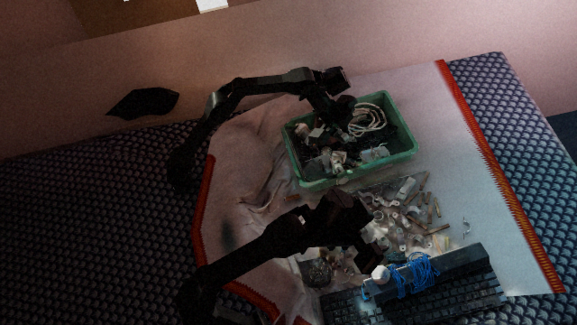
<question>What's the 3D distance the blue wire coil @ [422, 282] to the spot at pixel [545, 271]?</question>
<answer>Going straight from the blue wire coil @ [422, 282] to the spot at pixel [545, 271] covers 0.34 m.</answer>
<question>How far into the scene is the blue wire coil @ [422, 282], counting from the camera?</question>
<answer>The blue wire coil @ [422, 282] sits 1.33 m from the camera.</answer>
<question>Give the depth of the spot at pixel [545, 271] relative to the camera.</question>
<answer>The scene depth at the spot at pixel [545, 271] is 1.38 m.</answer>
<question>Could you tell me how far apart the spot at pixel [506, 235] and the spot at pixel [221, 147] really are?</question>
<answer>Straight-line distance, the spot at pixel [506, 235] to the spot at pixel [221, 147]: 0.94 m.</answer>
